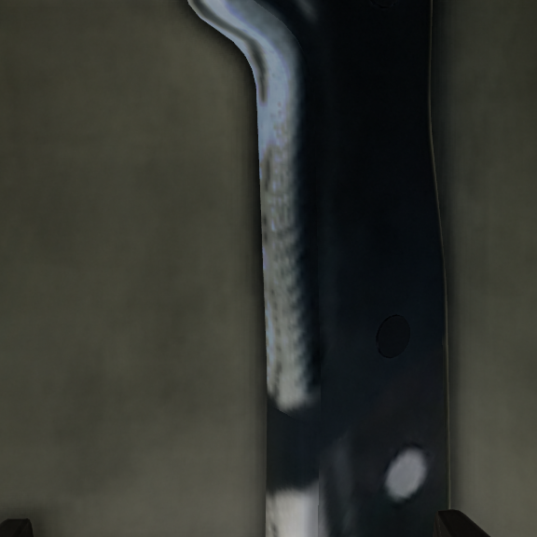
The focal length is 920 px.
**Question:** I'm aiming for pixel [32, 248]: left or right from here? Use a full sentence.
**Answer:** For alignment with pixel [32, 248], the direction of travel is left.

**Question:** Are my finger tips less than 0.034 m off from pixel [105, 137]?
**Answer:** Nope.

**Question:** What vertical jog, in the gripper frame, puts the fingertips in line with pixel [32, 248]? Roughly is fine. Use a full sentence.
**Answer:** From the hand camera's perspective, pixel [32, 248] is offset from the gripper centerline by 0.04 m up.

